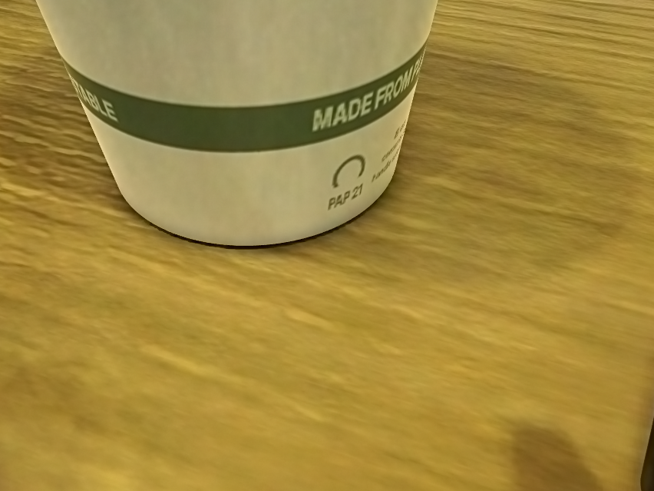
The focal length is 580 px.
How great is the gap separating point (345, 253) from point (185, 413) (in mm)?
39

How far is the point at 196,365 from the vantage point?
3.50 inches

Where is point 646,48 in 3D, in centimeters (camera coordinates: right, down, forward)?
(9.4, -5.8, 16.6)

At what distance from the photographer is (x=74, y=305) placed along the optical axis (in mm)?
96

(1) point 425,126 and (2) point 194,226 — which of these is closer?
(2) point 194,226

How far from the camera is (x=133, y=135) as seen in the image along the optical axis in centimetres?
9.0

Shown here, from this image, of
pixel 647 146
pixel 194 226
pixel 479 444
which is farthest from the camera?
pixel 647 146

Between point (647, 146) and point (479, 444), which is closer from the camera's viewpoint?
point (479, 444)

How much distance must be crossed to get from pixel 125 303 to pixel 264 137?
0.037m

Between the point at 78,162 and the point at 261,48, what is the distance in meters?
0.068

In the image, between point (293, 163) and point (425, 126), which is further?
point (425, 126)

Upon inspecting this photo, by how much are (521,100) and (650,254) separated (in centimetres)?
5.5

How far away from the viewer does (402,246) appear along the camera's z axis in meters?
0.107

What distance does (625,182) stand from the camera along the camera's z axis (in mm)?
121

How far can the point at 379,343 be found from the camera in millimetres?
92

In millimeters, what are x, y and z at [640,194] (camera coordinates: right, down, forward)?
(65, -11, 119)

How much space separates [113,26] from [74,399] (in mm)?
53

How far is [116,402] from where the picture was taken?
85 mm

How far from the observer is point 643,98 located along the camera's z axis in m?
0.145

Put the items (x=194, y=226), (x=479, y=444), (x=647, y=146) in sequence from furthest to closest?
(x=647, y=146), (x=194, y=226), (x=479, y=444)

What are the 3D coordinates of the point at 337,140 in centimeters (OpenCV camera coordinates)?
(0.2, -1.7, 9.1)

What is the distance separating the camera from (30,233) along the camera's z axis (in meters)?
0.108

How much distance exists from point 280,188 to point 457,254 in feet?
0.115
